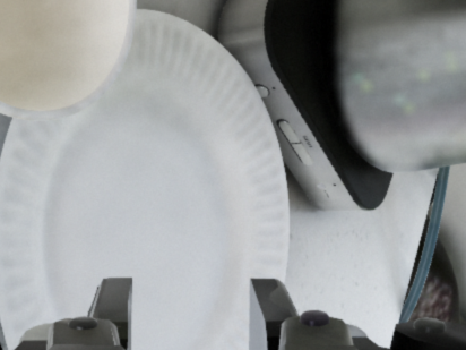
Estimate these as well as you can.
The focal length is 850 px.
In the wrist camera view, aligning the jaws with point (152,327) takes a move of 2.2 centimeters left and 7.8 centimeters down.
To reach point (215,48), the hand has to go right.
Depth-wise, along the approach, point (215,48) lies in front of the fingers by 28.8 centimeters.
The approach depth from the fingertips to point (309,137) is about 32.8 centimeters.
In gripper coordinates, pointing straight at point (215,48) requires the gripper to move up.
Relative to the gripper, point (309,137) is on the right.
